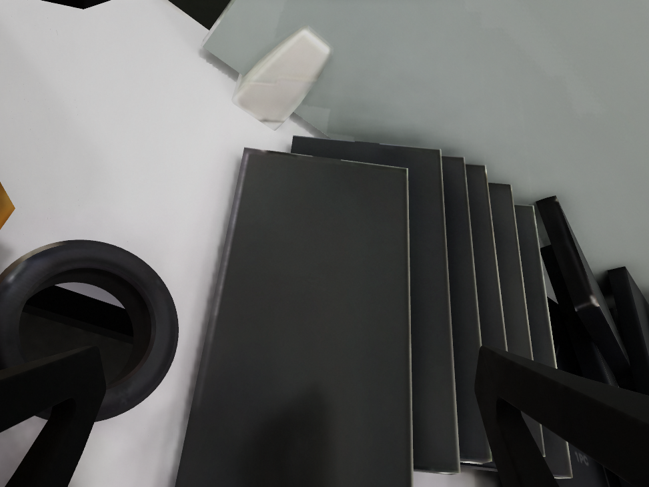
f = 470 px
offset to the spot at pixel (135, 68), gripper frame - left by 88 mm, then up by 77 mm, then forward by 156 mm
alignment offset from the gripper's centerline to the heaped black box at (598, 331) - right by 198 mm, then down by 89 mm
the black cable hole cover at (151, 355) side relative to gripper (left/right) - left
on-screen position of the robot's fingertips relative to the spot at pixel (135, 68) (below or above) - below
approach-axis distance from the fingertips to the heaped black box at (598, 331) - 173 mm
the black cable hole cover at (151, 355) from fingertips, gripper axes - left by 64 mm, then down by 38 mm, then forward by 65 mm
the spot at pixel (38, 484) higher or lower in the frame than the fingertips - lower
